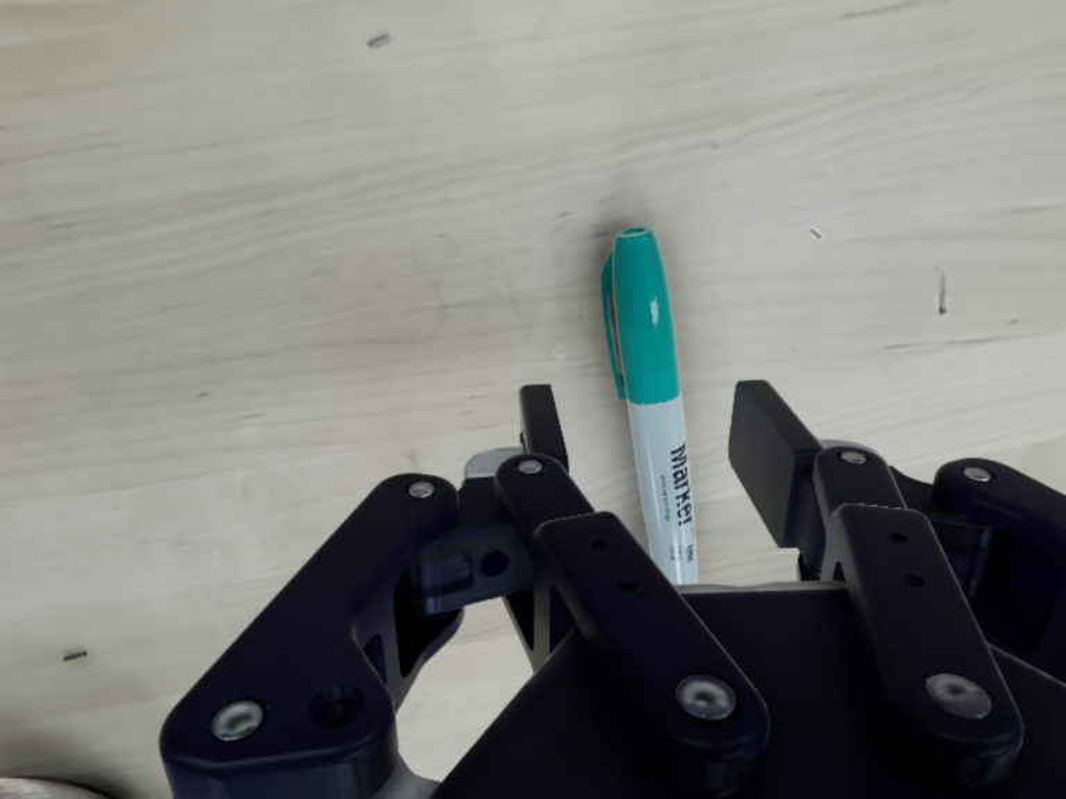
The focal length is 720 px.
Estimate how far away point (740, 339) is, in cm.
23.3
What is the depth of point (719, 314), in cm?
22.9
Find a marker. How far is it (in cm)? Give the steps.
Location: (666, 491)
Endpoints: (640, 492), (691, 486)
Apparent span = √((691 - 640)² + (492 - 486)²) = 51 px
Physical span ≈ 1.6 cm
Depth = focal length · physical span / apparent span = 720 · 1.6 / 51 = 22.6 cm
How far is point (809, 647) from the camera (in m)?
0.088
